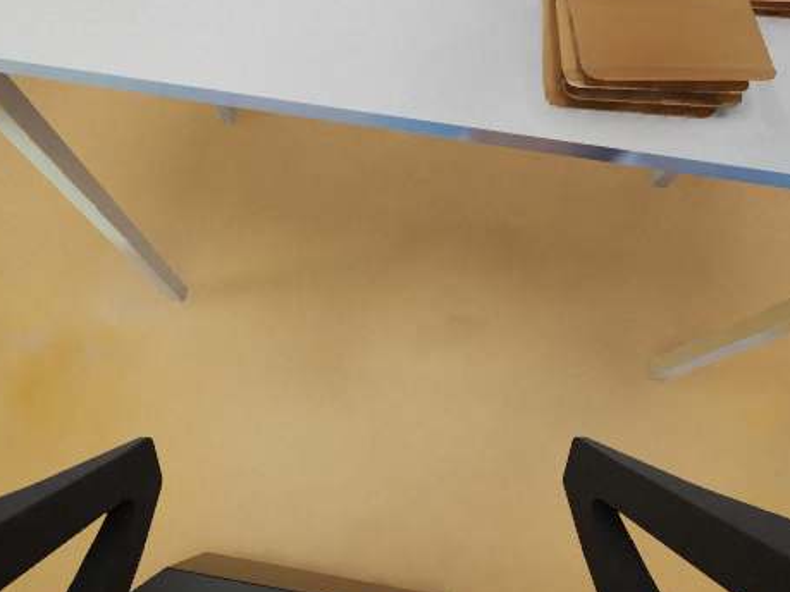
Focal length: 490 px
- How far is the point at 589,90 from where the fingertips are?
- Approx. 17.5 inches.
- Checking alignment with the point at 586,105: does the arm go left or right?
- Right.
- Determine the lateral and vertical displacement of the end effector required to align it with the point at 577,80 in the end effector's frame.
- Right by 7.1 inches and up by 3.6 inches.
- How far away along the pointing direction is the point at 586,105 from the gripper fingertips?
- Approx. 15.6 inches.
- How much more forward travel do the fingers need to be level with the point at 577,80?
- Approx. 14.9 inches.
